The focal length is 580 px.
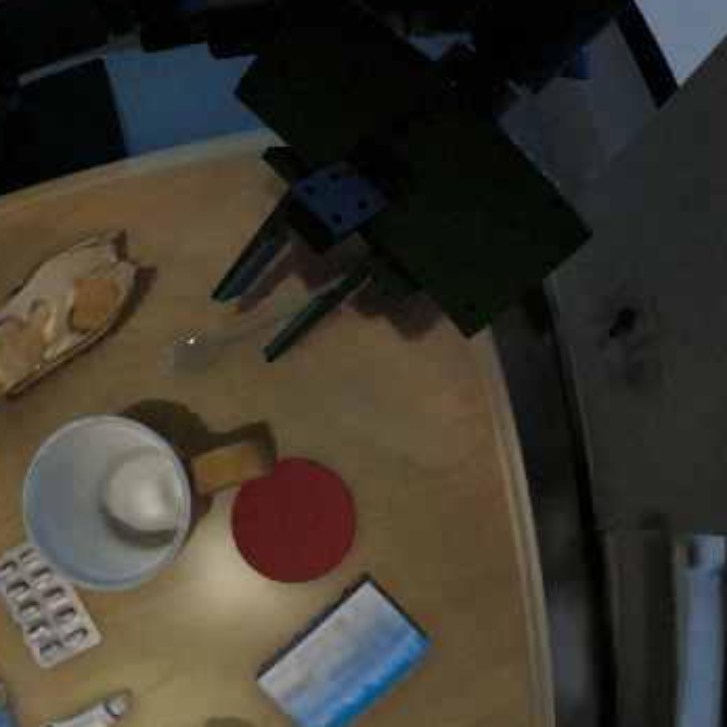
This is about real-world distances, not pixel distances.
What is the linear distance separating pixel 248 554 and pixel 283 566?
0.087 feet

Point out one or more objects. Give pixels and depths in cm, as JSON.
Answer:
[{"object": "crumpled brown wrapper", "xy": [28, 334], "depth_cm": 37.0}, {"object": "brown cup", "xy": [126, 526], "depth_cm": 36.4}]

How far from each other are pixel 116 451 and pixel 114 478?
0.098 ft

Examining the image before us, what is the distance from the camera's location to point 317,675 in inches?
13.75

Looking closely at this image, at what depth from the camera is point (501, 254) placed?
22.9 centimetres

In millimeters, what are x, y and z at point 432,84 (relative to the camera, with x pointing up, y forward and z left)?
(110, 216, -33)

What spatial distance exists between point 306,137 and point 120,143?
2.683 feet

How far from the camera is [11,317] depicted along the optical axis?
0.378m

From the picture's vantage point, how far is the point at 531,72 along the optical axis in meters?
0.206

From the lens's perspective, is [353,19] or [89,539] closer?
[353,19]

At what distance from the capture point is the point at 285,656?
348 mm

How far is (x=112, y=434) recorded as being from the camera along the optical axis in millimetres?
309

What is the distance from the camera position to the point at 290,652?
349mm

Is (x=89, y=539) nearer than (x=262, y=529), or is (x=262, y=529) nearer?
(x=89, y=539)

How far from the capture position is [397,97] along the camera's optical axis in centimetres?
22.2

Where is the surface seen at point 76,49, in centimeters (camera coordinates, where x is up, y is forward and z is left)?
(33.8, 49.1, 27.4)

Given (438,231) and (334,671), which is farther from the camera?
(334,671)

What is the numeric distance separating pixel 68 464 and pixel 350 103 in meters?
0.244
